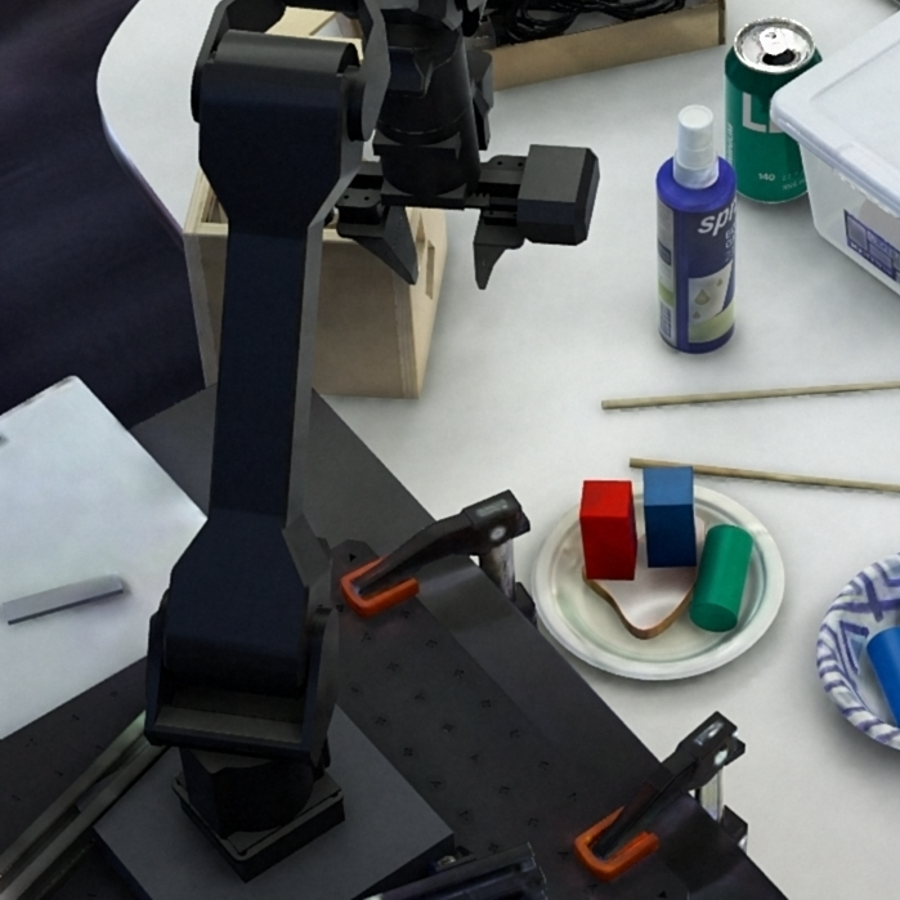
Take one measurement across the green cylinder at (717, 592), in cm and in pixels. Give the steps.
Real span ≈ 6.6 cm
Edge pixels: (710, 631), (732, 525)
Apparent span = √((732 - 710)² + (631 - 525)²) = 108 px
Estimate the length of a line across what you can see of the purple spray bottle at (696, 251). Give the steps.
Real span ≈ 5.0 cm
Edge pixels: (656, 251), (736, 251)
Apparent span = 736 - 656 = 80 px
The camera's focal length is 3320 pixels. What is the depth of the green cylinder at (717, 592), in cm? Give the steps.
Distance = focal length × real span / apparent span = 3320 × 6.6 / 108 = 202.9 cm
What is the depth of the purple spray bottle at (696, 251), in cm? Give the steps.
Distance = focal length × real span / apparent span = 3320 × 5.0 / 80 = 207.5 cm
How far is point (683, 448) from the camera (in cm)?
210.1
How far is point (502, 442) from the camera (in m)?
2.107
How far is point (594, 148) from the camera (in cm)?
229.6
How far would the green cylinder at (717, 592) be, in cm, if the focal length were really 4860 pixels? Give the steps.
Distance = focal length × real span / apparent span = 4860 × 6.6 / 108 = 297.0 cm
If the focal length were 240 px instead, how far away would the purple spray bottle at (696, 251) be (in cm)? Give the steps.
Distance = focal length × real span / apparent span = 240 × 5.0 / 80 = 15.0 cm
